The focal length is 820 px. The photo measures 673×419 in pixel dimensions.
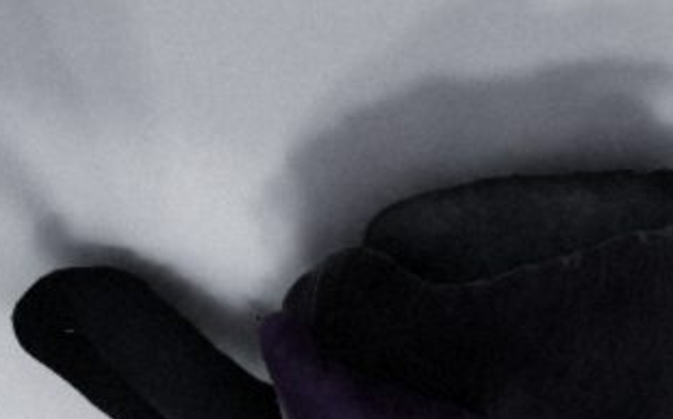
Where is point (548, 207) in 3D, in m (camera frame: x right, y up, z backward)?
(0.023, 0.000, -0.089)

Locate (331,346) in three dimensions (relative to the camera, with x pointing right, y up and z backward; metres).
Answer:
(0.000, -0.014, -0.085)

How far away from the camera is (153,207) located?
107 mm

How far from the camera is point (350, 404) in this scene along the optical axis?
8.0cm

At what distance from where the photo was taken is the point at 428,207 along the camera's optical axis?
93 millimetres

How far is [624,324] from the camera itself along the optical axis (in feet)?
0.239

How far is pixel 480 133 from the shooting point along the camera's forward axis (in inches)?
3.69

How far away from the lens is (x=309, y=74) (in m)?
0.094

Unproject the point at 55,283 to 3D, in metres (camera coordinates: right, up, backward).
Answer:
(-0.032, -0.009, -0.107)

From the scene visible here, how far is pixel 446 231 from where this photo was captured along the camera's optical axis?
9.1cm

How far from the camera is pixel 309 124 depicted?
0.319 feet

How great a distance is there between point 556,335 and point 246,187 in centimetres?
4.4

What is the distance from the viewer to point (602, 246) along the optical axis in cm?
8.0
